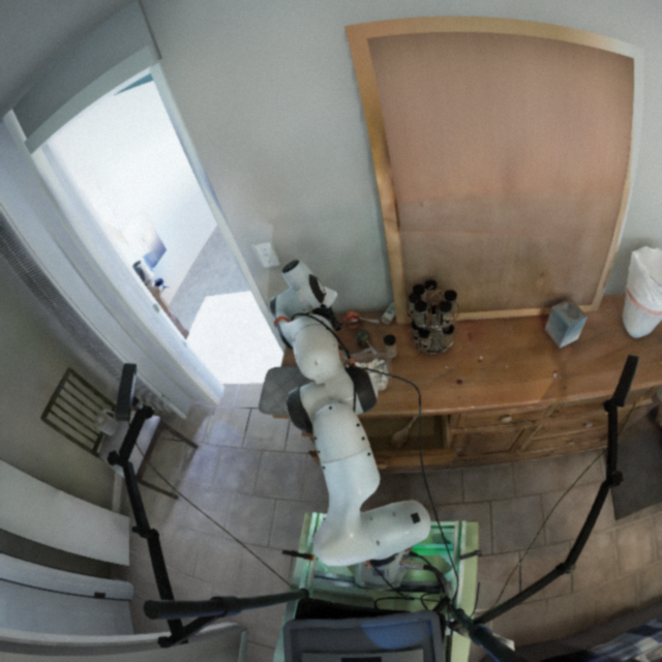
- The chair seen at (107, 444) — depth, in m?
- 1.663 m
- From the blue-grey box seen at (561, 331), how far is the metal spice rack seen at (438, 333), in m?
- 0.492 m
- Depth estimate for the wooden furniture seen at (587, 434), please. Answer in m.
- 1.267 m
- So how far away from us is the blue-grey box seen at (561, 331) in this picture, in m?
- 1.003 m
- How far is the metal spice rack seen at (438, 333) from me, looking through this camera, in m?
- 1.213 m
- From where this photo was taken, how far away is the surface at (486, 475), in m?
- 1.568 m
